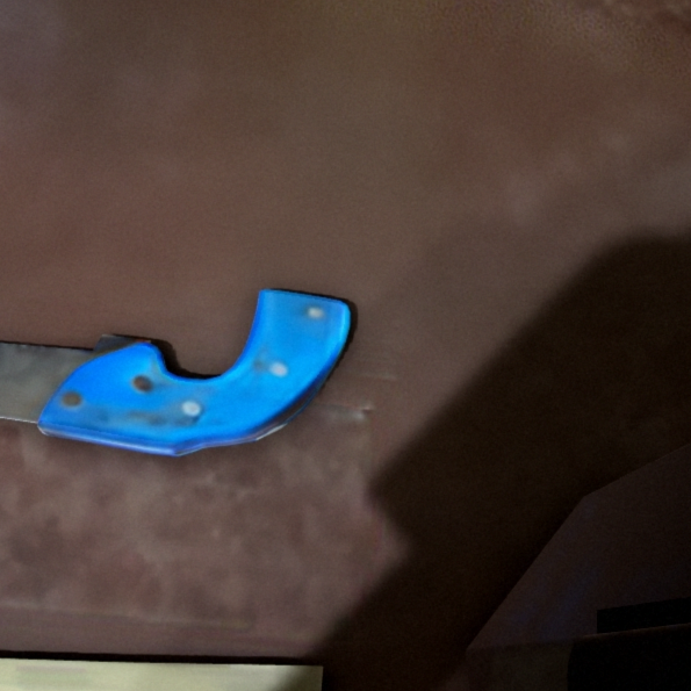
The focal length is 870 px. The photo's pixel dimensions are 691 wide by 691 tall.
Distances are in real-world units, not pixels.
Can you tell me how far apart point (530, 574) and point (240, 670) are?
0.13 meters

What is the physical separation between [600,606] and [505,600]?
124mm

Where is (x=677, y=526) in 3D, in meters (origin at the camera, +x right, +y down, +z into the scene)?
(0.092, 0.050, 0.243)

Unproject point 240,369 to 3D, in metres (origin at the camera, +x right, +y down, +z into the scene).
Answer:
(-0.051, 0.012, 0.421)

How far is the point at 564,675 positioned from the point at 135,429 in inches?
9.02

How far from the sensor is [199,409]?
412 millimetres

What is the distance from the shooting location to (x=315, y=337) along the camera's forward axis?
0.43 meters

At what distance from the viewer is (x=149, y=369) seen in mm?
417

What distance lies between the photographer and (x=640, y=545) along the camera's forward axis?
260 mm

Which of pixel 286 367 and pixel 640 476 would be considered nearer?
pixel 640 476

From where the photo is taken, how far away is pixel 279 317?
0.43m

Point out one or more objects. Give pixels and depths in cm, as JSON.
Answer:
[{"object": "saw", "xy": [121, 403], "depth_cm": 41.0}]

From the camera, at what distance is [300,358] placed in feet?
1.40

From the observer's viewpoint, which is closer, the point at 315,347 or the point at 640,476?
the point at 640,476

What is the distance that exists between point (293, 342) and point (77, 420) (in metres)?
0.11

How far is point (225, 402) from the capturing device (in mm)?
415

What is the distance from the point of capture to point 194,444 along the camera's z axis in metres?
0.41

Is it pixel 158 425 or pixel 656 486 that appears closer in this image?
pixel 656 486
